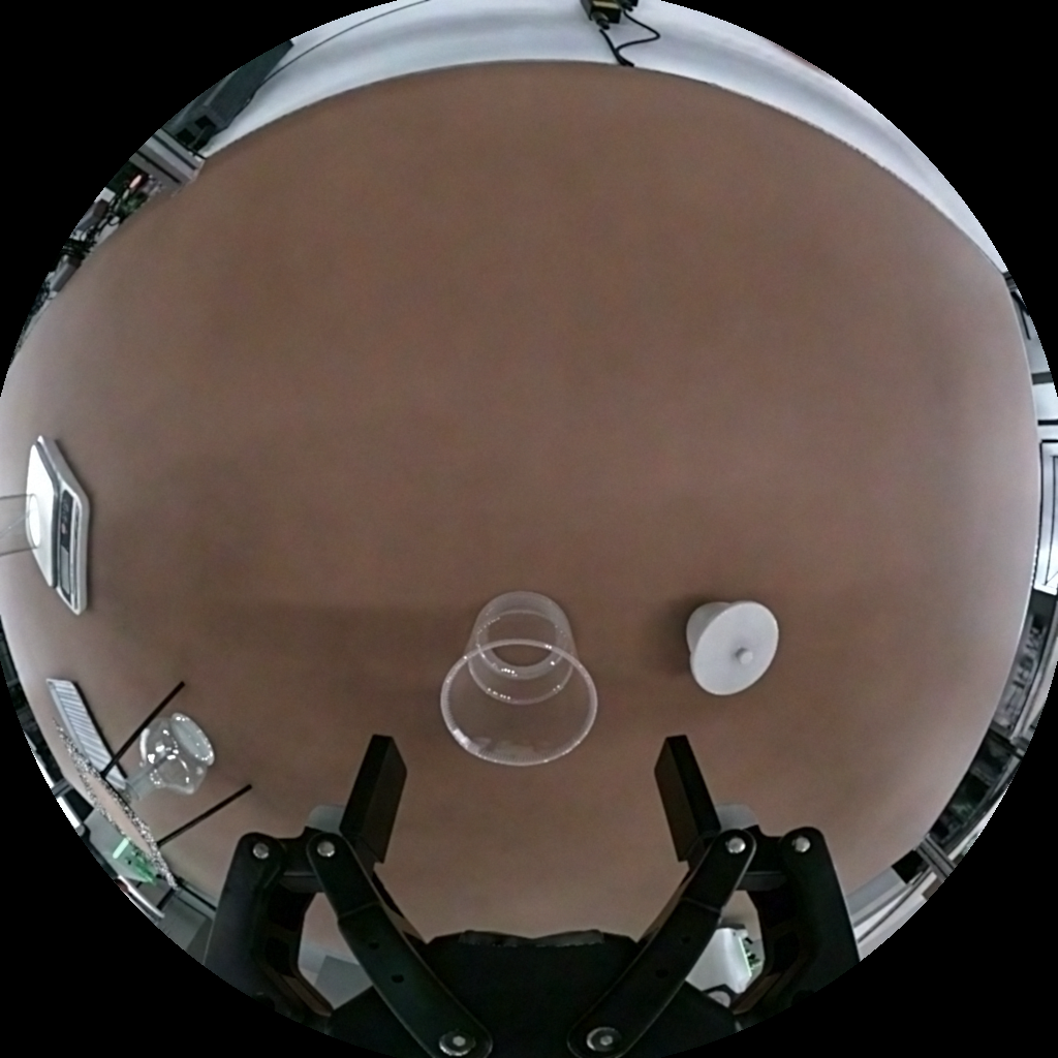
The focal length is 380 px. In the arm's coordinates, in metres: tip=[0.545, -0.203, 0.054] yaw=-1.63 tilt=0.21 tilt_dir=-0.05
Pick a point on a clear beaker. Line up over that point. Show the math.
Clear beaker: at (529, 662)
Going straight down, the gripper lands at: (530, 666)
Gap right in the picture ~ 0.000 m
Gap up in the picture ~ 0.001 m
Picture right, in the arm's axes = (cos(yaw), sin(yaw)) = (cos(-1.63), sin(-1.63)) = (-0.059, -0.998)
Picture up, in the arm's axes = (-sin(yaw), cos(yaw)) = (0.998, -0.059)
Move = gap right * picture right + gap up * picture up = 0.000 * (-0.059, -0.998) + 0.001 * (0.998, -0.059) = (0.001, 0.000) m
Goal = tip + move = (0.545, -0.203) + (0.001, 0.000) = (0.546, -0.203) m
Length of the move = sqrt(0.001**2 + 0.000**2) = 0.001 m
Lined up before the move (within 0.02 m)? 0.001 < 0.02, so yes
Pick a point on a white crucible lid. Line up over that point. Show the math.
White crucible lid: at (721, 656)
Going straight down, the gripper lands at: (530, 666)
Gap right in the picture ~ 0.093 m
Gap up in the picture ~ 0.005 m
Picture right, in the arm's axes = (cos(yaw), sin(yaw)) = (cos(-1.63), sin(-1.63)) = (-0.059, -0.998)
Picture up, in the arm's axes = (-sin(yaw), cos(yaw)) = (0.998, -0.059)
Move = gap right * picture right + gap up * picture up = 0.093 * (-0.059, -0.998) + 0.005 * (0.998, -0.059) = (0.000, -0.093) m
Goal = tip + move = (0.545, -0.203) + (0.000, -0.093) = (0.545, -0.296) m
Length of the move = sqrt(0.000**2 + (-0.093)**2) = 0.093 m
Lined up before the move (within 0.02 m)? 0.093 >= 0.02, so no
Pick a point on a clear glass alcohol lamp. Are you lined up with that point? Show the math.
Clear glass alcohol lamp: at (173, 756)
Going straight down, the gripper lands at: (530, 666)
Gap right in the picture ~ -0.293 m
Gap up in the picture ~ -0.120 m
Picture right, in the arm's axes = (cos(yaw), sin(yaw)) = (cos(-1.63), sin(-1.63)) = (-0.059, -0.998)
Picture up, in the arm's axes = (-sin(yaw), cos(yaw)) = (0.998, -0.059)
Move = gap right * picture right + gap up * picture up = -0.293 * (-0.059, -0.998) + (-0.120) * (0.998, -0.059) = (-0.102, 0.299) m
Goal = tip + move = (0.545, -0.203) + (-0.102, 0.299) = (0.443, 0.096) m
Length of the move = sqrt((-0.102)**2 + 0.299**2) = 0.316 m
Lined up (within 0.02 m)? 0.316 >= 0.02, so no
